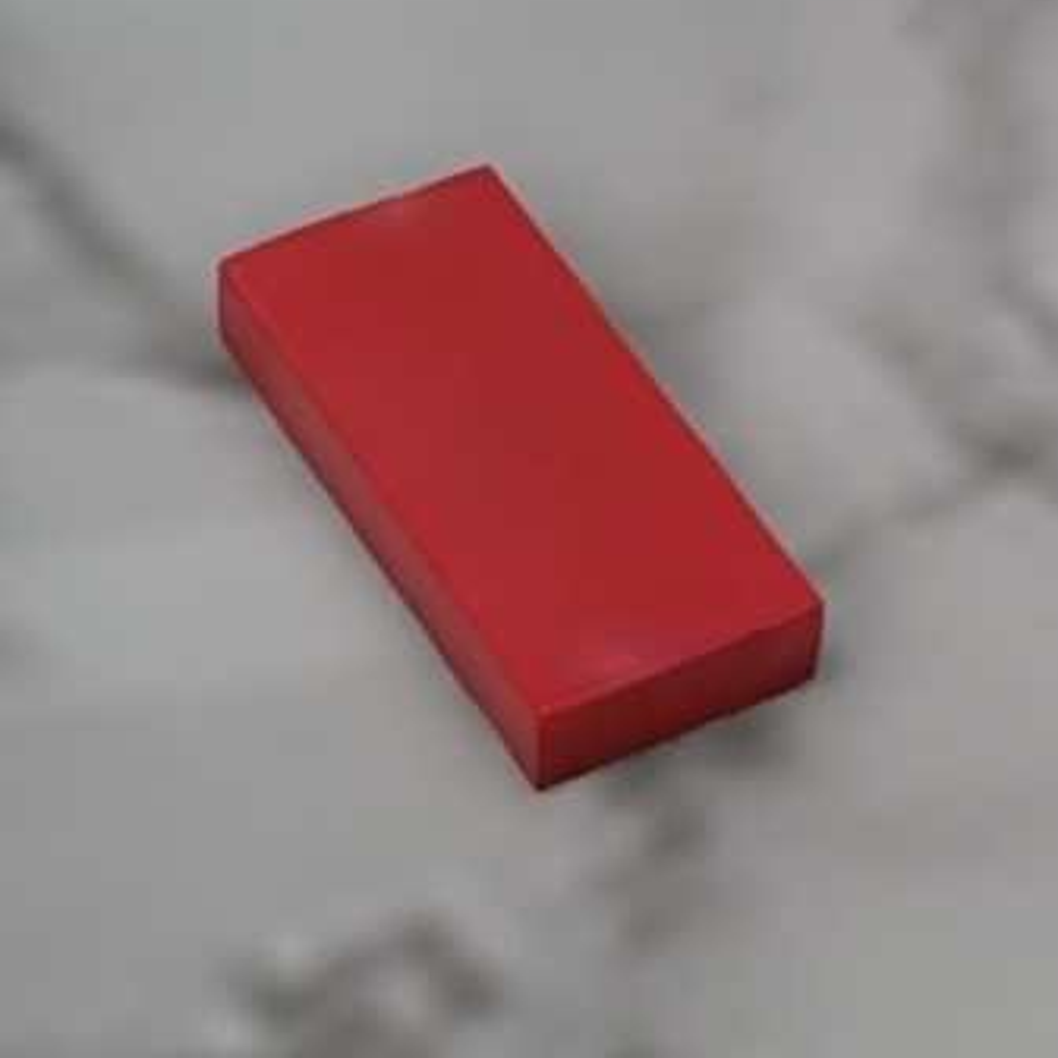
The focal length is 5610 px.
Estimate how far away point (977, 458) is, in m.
0.354
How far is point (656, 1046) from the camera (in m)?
0.318
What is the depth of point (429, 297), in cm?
34.9
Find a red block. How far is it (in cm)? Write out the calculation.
Location: (480, 347)
Endpoints: (378, 567), (651, 374)
Apparent size = √((651 − 378)² + (567 − 374)²) = 334 px
Physical size ≈ 2.0 cm
Depth = focal length × physical size / apparent size = 5610 × 2.0 / 334 = 33.6 cm
